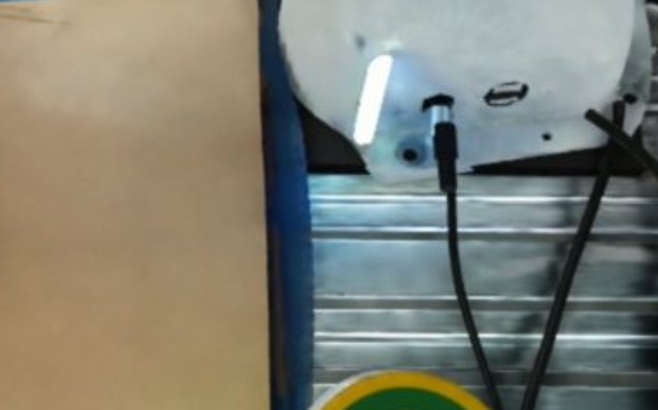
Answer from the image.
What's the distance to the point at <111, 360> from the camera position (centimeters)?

35.2

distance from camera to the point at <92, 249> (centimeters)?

37.8

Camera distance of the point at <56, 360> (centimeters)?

35.4

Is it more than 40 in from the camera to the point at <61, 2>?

No.

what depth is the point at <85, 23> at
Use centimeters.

43.8

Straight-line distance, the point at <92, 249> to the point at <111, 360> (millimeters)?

62

